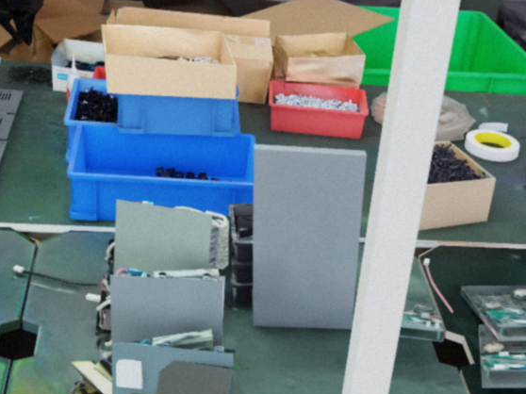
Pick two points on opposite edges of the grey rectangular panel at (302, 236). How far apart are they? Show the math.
Real span ≈ 14.5 cm
Edge pixels: (252, 235), (359, 238)
Span in the image = sqrt((359 - 252)^2 + (238 - 235)^2) = 107 px
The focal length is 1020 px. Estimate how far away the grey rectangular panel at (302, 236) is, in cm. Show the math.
Distance = focal length * real span / span in the image = 1020 * 14.5 / 107 = 138.2 cm
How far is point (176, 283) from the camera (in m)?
1.255
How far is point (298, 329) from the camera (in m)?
1.475
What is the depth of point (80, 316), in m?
1.428
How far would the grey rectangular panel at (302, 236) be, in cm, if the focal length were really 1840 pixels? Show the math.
Distance = focal length * real span / span in the image = 1840 * 14.5 / 107 = 249.3 cm
